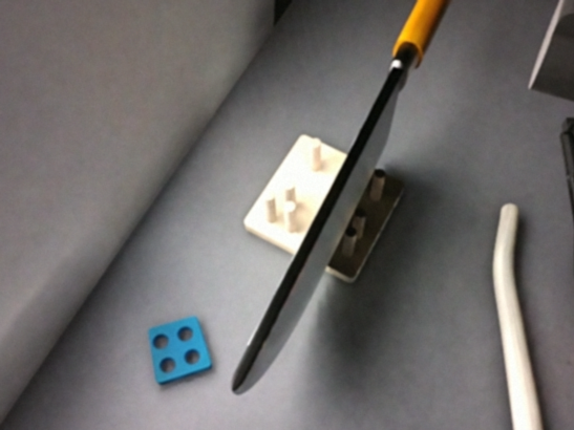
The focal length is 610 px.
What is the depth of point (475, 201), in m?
0.552
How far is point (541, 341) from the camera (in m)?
0.496
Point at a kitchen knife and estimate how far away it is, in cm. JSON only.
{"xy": [376, 133], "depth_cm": 43.0}
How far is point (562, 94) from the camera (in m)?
0.369
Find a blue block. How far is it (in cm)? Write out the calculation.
Pixel: (170, 331)
Opposite edges: (169, 323), (185, 377)
Size in pixels = √((185 − 169)² + (377 − 323)²) = 56 px
Actual size ≈ 4.5 cm
Depth = focal length × actual size ÷ size in pixels = 610 × 4.5 ÷ 56 = 49.0 cm
